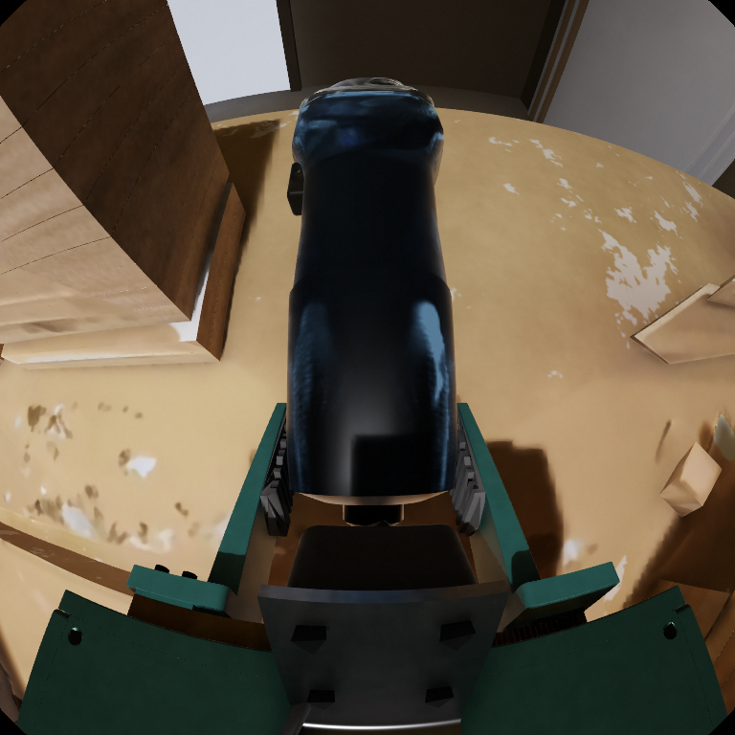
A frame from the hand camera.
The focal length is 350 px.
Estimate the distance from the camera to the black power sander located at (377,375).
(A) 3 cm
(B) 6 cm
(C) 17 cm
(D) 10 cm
D
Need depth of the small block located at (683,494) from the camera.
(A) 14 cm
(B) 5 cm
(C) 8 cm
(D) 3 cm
A
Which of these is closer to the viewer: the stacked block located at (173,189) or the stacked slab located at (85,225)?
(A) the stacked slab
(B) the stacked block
A
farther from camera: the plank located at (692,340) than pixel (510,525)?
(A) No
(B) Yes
B
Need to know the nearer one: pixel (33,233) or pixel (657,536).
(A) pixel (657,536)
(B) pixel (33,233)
B
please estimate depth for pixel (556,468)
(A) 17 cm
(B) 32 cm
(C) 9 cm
A
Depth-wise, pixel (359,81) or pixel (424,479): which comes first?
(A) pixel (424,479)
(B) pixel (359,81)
A
